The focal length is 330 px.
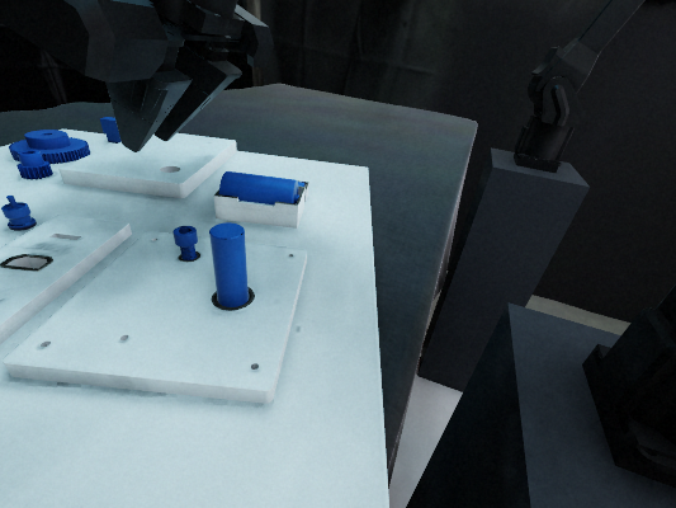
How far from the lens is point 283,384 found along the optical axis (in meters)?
0.15

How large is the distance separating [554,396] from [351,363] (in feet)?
0.35

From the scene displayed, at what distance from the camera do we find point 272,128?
562 mm

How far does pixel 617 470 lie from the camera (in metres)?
0.14

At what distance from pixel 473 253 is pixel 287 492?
1.836 feet

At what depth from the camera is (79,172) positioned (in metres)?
0.29

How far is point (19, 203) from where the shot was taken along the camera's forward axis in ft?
0.76

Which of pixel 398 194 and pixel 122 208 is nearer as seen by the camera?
pixel 122 208

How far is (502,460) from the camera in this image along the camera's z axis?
6.42 inches

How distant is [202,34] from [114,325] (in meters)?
0.17

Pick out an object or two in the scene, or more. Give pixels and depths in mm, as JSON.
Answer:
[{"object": "thick blue cylinder", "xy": [234, 182], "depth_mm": 263}, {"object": "small blue gear", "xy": [39, 168], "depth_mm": 295}, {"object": "blue upright peg", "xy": [230, 259], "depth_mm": 160}]

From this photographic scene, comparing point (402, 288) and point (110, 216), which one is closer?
point (402, 288)

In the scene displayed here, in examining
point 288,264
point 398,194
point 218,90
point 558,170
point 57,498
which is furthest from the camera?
point 558,170

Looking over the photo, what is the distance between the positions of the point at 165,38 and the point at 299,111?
599mm

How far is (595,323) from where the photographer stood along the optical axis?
54.74 inches

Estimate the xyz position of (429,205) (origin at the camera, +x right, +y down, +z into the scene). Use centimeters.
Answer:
(10.1, -5.4, 36.2)

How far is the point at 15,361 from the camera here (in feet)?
0.45

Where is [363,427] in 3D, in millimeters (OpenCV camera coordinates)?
(11, 71, 137)
